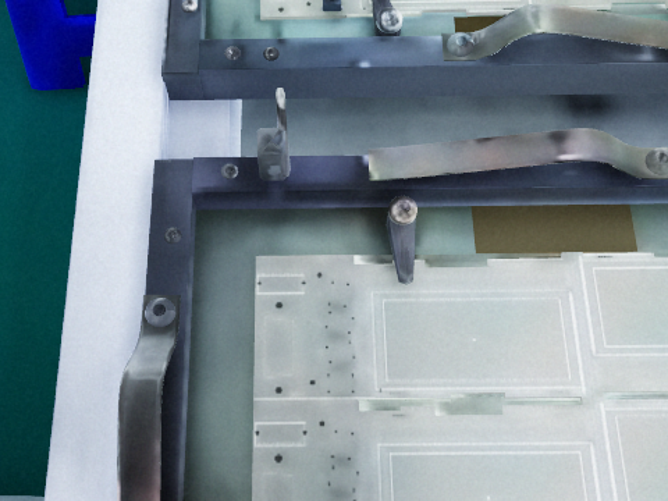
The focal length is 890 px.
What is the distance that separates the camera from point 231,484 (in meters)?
0.24

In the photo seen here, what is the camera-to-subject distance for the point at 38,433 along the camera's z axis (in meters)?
0.97

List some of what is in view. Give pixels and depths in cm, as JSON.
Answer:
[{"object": "solder pallet", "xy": [224, 57], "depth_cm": 28.1}]

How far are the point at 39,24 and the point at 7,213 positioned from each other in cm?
23.2

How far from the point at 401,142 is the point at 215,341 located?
4.92 inches

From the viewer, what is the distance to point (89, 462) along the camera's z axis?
0.23 metres

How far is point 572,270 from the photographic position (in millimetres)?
264

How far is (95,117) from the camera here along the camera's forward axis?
279 mm

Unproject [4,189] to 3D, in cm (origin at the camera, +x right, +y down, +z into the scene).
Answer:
(-40.9, -7.5, 109.3)

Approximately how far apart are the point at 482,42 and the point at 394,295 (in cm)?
8.7

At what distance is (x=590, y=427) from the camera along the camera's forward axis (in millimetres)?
245

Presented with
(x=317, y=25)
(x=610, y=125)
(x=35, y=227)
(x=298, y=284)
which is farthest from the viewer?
(x=35, y=227)

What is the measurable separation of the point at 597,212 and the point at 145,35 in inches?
6.10

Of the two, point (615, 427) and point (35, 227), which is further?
point (35, 227)

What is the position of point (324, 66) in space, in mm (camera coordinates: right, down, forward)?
(-3, -58, 281)

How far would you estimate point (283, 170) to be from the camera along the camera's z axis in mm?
248

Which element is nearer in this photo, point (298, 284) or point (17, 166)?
point (298, 284)

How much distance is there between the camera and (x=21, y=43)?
1081 mm
